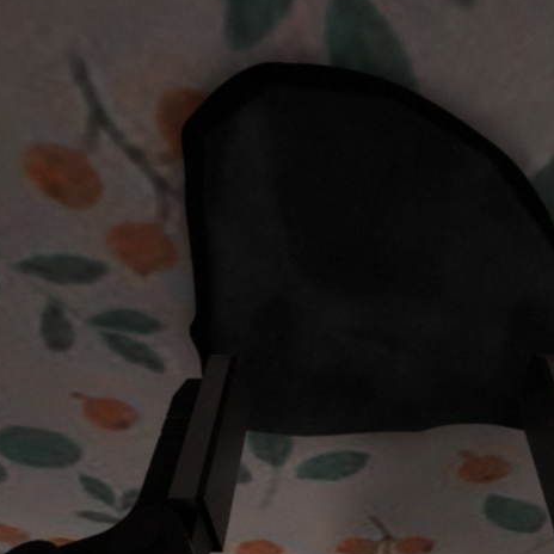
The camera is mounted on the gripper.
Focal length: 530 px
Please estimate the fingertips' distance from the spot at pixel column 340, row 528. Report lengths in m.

roughly 0.17 m

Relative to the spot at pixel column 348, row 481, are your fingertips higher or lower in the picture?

higher

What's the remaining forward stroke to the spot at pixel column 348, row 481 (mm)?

roughly 42 mm

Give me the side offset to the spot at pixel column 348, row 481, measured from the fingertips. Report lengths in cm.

left 1 cm

